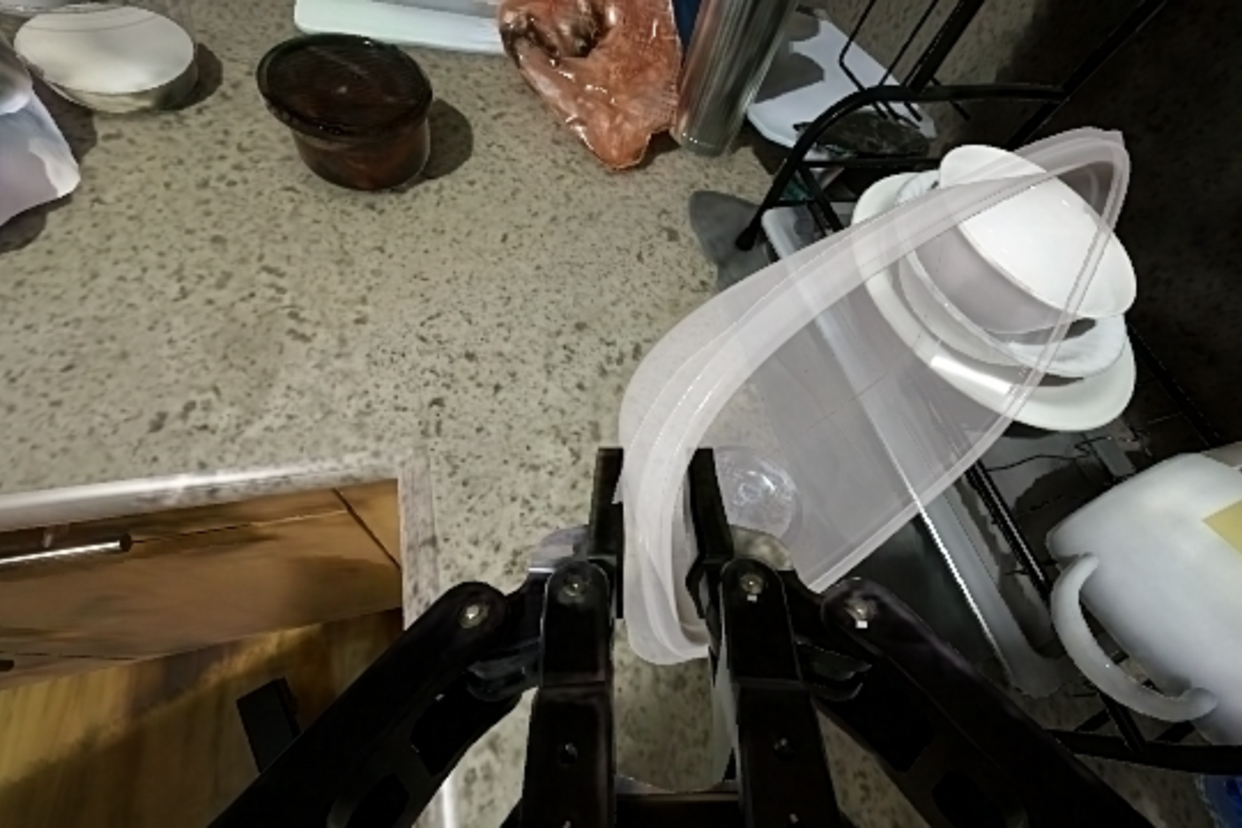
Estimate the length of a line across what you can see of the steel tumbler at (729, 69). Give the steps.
Physical size ~ 6.9 cm
Endpoints: (687, 50), (761, 84)
Size in pixels = sqrt((761 - 687)**2 + (84 - 50)**2) = 81 px
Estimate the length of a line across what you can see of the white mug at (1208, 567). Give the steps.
Physical size ~ 12.6 cm
Endpoints: (1208, 458), (1208, 740)
Size in pixels = 740 - 458 = 282 px
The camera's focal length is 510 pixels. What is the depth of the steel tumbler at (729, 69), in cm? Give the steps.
Distance from the camera = focal length * physical size / size in pixels = 510 * 6.9 / 81 = 43.4 cm
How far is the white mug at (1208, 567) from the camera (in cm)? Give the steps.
Distance from the camera = focal length * physical size / size in pixels = 510 * 12.6 / 282 = 22.8 cm
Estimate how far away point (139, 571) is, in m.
0.44
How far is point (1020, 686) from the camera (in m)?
0.28
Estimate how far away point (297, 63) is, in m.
0.35
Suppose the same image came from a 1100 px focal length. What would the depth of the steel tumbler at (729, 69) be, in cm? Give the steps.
Distance from the camera = focal length * physical size / size in pixels = 1100 * 6.9 / 81 = 93.7 cm
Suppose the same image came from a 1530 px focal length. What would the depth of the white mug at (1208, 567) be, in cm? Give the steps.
Distance from the camera = focal length * physical size / size in pixels = 1530 * 12.6 / 282 = 68.4 cm
